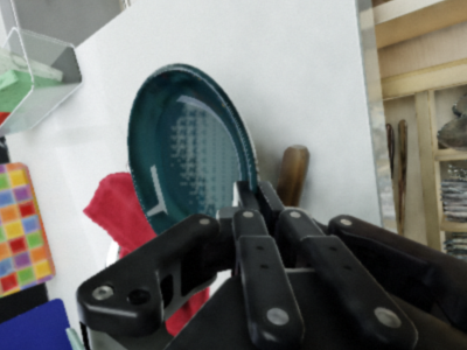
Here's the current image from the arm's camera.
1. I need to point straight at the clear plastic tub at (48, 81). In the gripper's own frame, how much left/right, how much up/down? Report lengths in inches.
7.3 in to the left, 1.8 in up
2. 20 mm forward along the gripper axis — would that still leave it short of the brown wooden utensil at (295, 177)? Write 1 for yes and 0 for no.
1
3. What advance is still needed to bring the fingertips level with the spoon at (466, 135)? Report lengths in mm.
112 mm
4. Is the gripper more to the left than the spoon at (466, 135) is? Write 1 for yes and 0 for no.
1
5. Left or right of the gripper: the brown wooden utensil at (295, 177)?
right
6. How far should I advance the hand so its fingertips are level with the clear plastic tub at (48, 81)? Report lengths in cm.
20.2 cm
